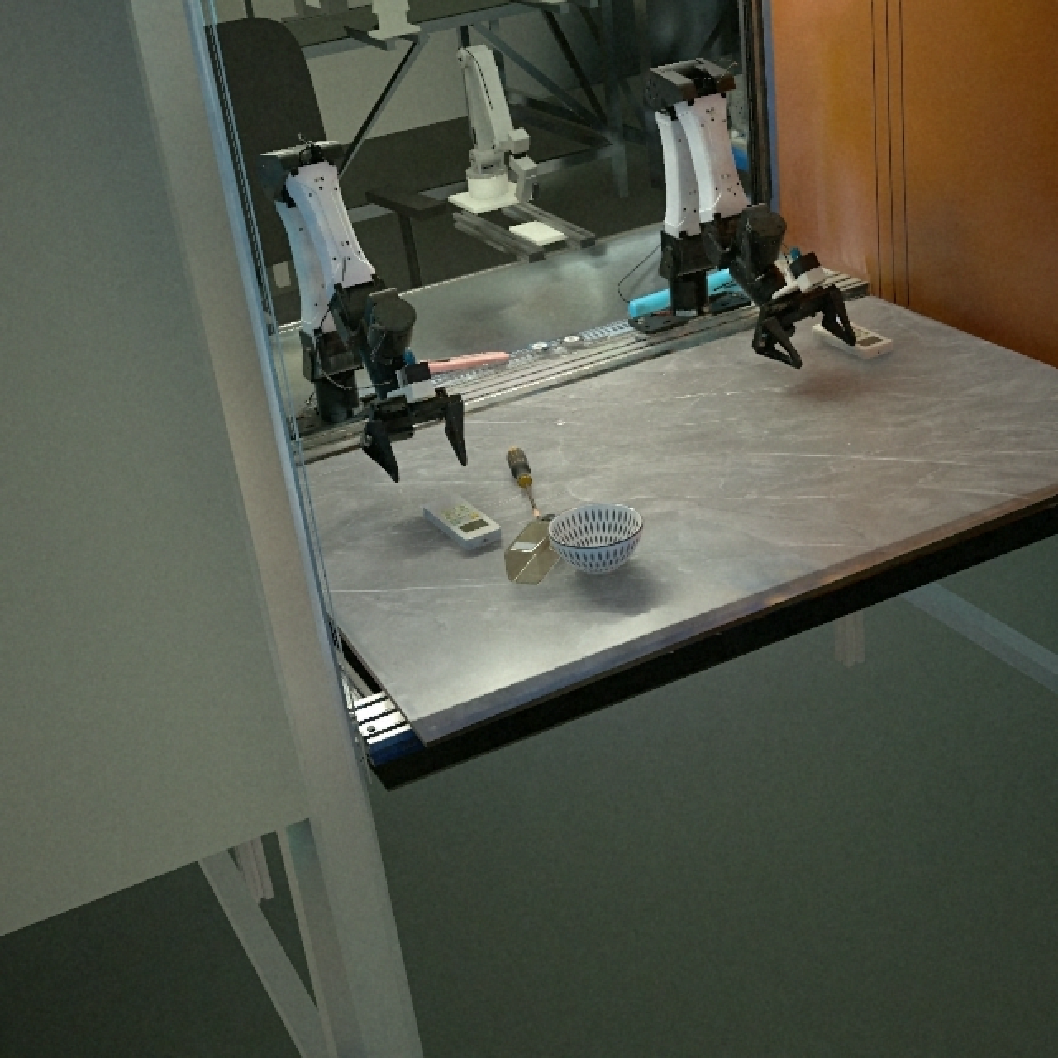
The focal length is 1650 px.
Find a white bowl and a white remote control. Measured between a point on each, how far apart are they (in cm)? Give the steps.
White bowl: at (594, 538), depth ≈ 200.7 cm
White remote control: at (470, 534), depth ≈ 206.0 cm
Gap in the image plane ≈ 15.3 cm
Depth gap = 206.0 - 200.7 = 5.3 cm
Straight-line distance = √(gap in the image plane² + depth gap²) = √(15.3² + 5.3²) = 16.2 cm
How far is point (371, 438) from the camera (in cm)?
212.6
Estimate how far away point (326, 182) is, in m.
2.216
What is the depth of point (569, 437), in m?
2.336
